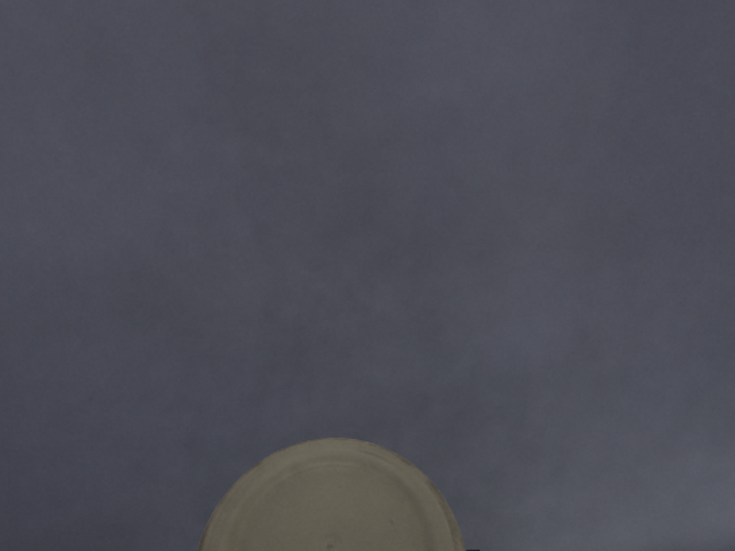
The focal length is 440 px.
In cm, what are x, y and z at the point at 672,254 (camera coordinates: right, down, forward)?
(25.3, -2.0, 38.0)

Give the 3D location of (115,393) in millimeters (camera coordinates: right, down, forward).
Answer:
(-182, 84, 310)

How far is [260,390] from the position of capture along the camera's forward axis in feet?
1.107

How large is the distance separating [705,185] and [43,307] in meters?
0.497

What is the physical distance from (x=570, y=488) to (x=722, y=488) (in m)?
0.201

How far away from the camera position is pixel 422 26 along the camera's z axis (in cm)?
26.2

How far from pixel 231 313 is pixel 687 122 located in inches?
14.39

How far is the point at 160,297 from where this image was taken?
290mm

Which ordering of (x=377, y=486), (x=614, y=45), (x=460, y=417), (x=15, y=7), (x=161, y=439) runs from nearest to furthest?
(x=377, y=486), (x=15, y=7), (x=614, y=45), (x=161, y=439), (x=460, y=417)

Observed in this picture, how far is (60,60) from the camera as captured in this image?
0.733 ft

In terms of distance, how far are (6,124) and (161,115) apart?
0.084 m

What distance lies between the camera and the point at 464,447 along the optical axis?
0.411m

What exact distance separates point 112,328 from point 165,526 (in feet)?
0.610

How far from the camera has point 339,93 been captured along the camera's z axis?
0.873 feet

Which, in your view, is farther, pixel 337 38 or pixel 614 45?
pixel 614 45

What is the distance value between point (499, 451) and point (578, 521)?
154 millimetres

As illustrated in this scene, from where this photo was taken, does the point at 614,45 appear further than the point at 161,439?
No

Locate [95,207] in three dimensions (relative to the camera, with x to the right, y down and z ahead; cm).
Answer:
(-16.9, -4.3, 25.8)

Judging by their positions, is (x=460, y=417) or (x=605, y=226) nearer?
(x=605, y=226)

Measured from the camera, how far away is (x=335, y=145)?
0.912 feet

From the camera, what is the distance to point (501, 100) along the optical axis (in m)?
0.293

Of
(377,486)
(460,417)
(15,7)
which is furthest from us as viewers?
(460,417)

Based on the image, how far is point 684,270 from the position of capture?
0.390m
